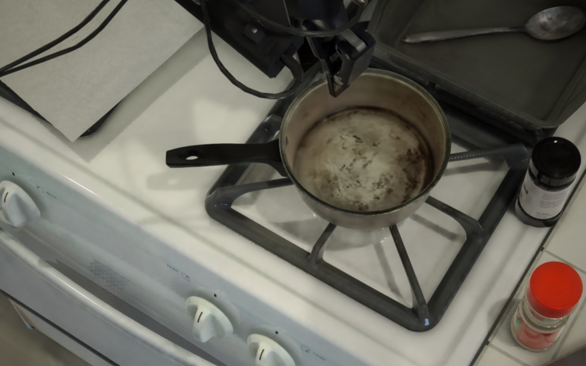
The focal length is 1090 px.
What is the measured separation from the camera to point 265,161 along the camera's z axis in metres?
1.034

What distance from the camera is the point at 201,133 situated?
113.6 cm

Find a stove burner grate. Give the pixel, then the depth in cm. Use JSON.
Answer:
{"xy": [222, 204], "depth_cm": 108.6}

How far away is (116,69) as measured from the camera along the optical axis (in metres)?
1.139

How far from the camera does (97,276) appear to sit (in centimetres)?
130.0

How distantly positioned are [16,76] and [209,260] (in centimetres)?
29.1

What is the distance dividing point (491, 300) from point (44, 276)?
1.683 feet

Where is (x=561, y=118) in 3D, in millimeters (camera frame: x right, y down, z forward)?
(257, -61, 1040)

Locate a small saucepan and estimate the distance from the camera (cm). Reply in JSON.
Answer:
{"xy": [390, 123], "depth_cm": 109.8}

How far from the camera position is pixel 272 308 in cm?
104.1

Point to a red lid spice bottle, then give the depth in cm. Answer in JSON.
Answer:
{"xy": [542, 333], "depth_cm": 96.0}

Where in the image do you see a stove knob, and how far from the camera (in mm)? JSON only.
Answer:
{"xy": [218, 326], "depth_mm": 1104}

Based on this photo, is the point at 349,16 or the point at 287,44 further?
the point at 349,16

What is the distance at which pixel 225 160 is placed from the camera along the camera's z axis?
1028 millimetres

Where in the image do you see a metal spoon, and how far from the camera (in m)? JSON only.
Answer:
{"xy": [559, 23], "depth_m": 1.140}

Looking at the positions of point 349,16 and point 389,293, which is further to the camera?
point 349,16

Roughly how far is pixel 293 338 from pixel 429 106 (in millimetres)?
261

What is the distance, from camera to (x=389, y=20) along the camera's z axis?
111.8 cm

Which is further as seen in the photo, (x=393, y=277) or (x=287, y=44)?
(x=393, y=277)

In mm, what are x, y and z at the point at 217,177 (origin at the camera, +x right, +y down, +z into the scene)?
(-77, -6, 1111)

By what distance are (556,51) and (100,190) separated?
491 millimetres

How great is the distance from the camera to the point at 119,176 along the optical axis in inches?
43.92
